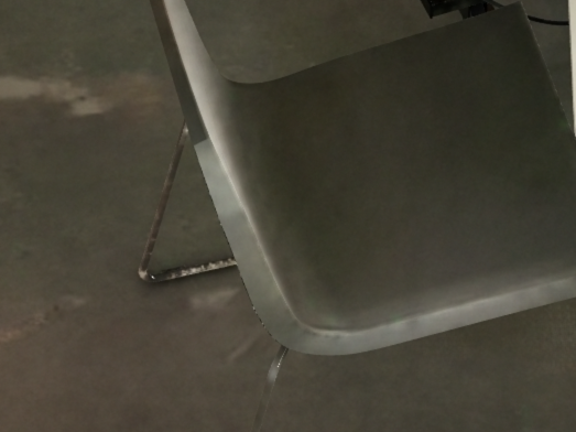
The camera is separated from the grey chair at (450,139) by 15 ft.
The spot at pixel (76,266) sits 16 ft from the camera.
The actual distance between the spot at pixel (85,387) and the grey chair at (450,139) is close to 2 ft.
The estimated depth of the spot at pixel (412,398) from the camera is 16 ft.
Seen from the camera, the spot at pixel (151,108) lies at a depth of 17 ft.
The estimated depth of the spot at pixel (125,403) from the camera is 16 ft.
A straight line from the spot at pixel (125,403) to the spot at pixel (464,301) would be 2 ft long.
